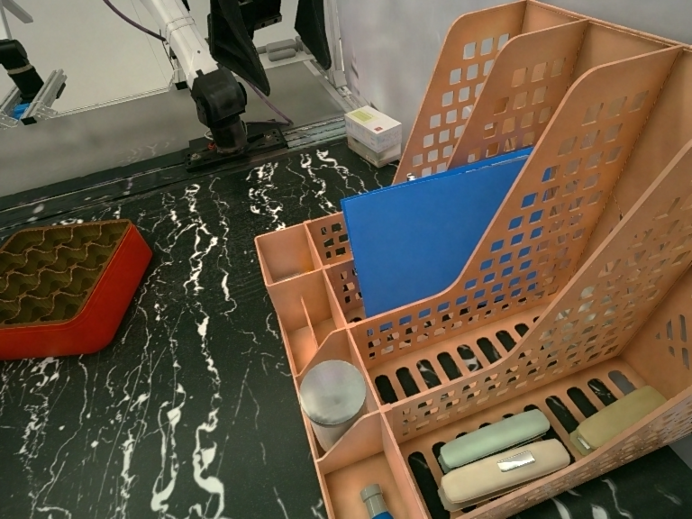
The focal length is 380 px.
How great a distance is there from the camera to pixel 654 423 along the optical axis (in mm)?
226

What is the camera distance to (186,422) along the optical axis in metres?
0.388

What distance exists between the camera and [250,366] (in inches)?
16.77

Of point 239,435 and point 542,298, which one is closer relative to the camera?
point 239,435

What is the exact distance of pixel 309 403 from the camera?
29.8cm

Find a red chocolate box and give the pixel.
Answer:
[81, 338]

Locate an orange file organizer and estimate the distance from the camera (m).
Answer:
[597, 93], 0.252 m

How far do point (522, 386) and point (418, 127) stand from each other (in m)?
0.286

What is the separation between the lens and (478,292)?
43.1cm

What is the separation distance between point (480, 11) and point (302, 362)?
1.294 feet

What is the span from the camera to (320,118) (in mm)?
847

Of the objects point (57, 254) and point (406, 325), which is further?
point (57, 254)

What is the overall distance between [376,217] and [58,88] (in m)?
1.361

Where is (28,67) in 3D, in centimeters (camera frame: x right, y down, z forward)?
(-96.1, -58.2, 113.6)

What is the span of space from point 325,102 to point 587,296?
786mm

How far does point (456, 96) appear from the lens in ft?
1.321

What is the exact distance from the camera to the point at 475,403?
342 mm

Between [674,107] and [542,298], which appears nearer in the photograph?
[674,107]

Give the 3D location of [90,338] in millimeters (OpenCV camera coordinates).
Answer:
(-304, 94, 446)
